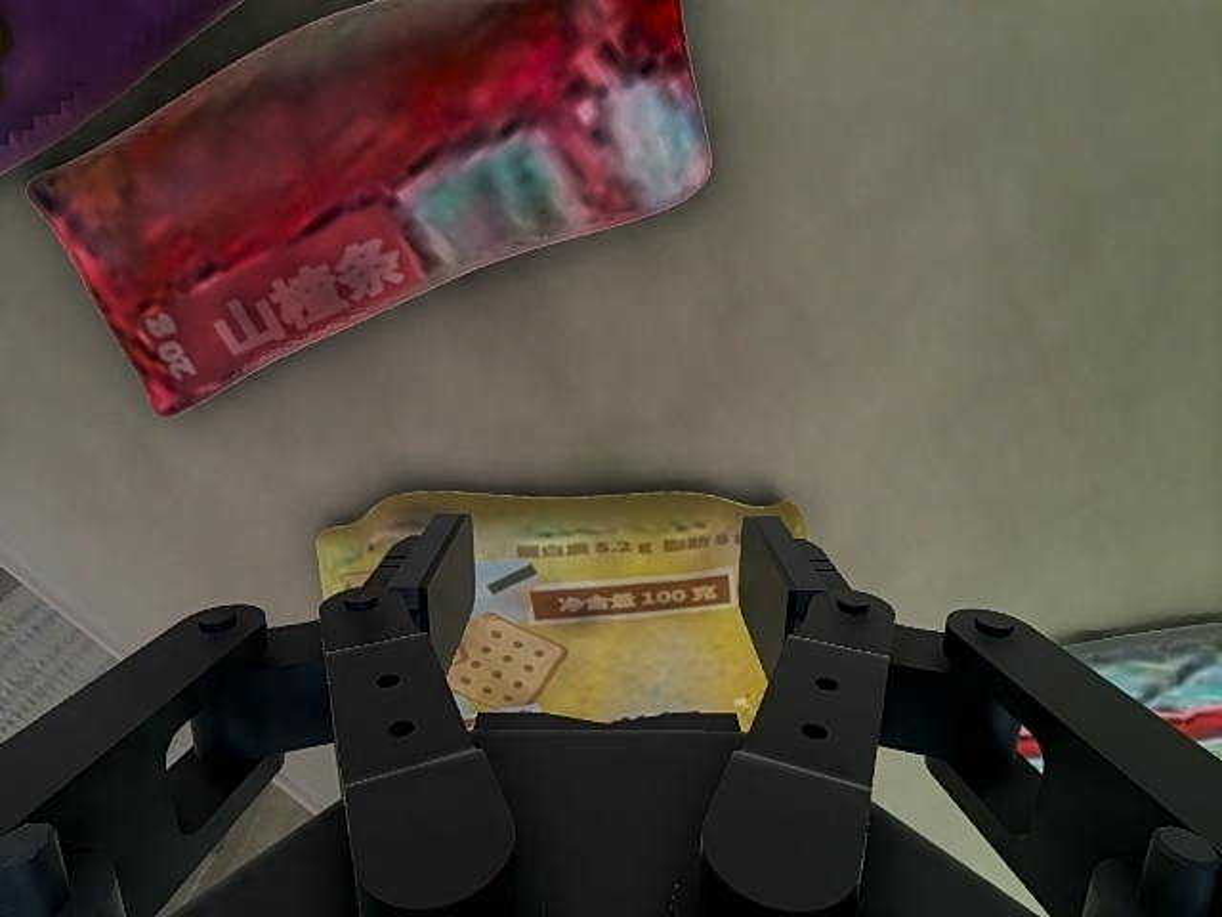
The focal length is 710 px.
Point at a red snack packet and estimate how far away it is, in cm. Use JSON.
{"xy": [291, 144], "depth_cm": 16.0}
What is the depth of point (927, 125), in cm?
17.5
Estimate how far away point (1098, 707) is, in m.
0.08
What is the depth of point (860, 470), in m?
0.22
